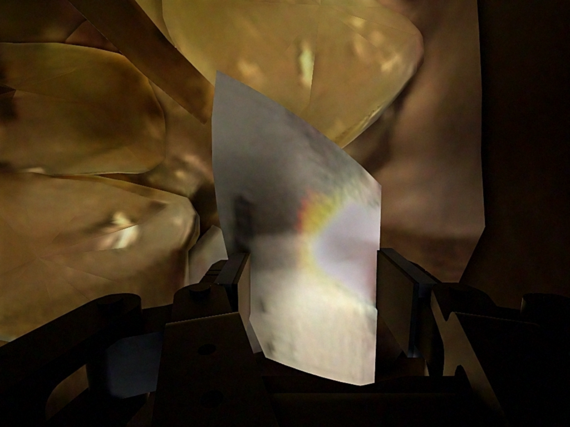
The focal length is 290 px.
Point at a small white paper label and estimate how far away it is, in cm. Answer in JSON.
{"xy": [320, 326], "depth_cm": 10.6}
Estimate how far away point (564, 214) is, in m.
0.153
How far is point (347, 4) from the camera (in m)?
0.160
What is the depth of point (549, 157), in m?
0.156
